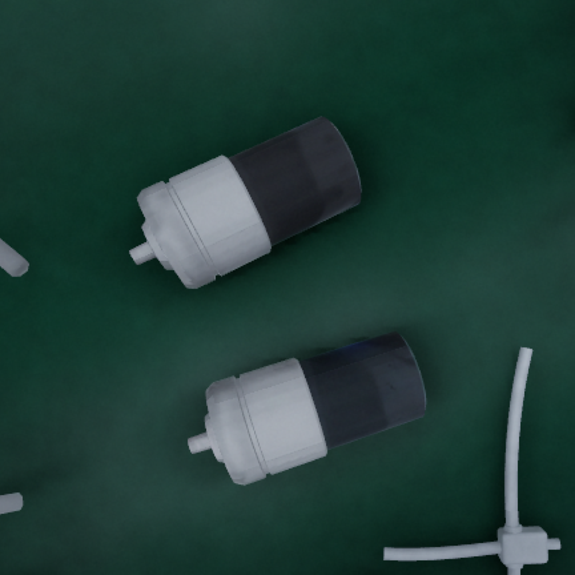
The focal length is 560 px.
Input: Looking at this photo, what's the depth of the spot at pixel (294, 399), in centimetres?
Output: 13.1 cm.
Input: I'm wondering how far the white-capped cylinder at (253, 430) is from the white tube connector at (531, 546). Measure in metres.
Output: 0.085 m.
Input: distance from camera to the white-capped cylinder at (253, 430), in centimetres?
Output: 13.0 cm.
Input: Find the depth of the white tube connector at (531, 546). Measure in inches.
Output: 5.5 in.
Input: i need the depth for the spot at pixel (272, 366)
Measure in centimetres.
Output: 14.1 cm.
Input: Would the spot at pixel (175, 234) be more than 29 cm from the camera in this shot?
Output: No.
